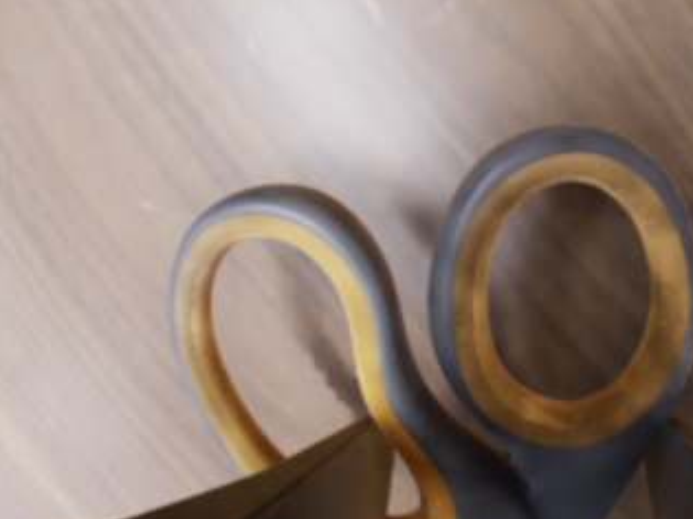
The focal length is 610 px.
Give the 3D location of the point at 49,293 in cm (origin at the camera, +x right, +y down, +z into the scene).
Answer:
(-8.0, 0.9, 15.0)

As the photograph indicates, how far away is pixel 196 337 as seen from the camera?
0.098m

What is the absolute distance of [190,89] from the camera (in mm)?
125

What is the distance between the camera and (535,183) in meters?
0.078

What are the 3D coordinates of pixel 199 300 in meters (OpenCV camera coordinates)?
(-0.024, 0.006, 0.097)

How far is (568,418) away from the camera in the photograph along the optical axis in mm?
88

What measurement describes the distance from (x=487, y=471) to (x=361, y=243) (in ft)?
0.138

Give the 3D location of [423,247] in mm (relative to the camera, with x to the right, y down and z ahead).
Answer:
(15, -2, 121)

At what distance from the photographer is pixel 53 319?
15.2cm

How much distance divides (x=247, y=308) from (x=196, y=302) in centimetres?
3.9

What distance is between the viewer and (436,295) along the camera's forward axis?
8.5 centimetres

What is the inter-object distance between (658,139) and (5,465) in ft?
0.691

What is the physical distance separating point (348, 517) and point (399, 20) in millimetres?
87

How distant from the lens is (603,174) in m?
0.076

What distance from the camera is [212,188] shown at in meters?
0.130

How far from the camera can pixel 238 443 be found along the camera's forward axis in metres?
0.101
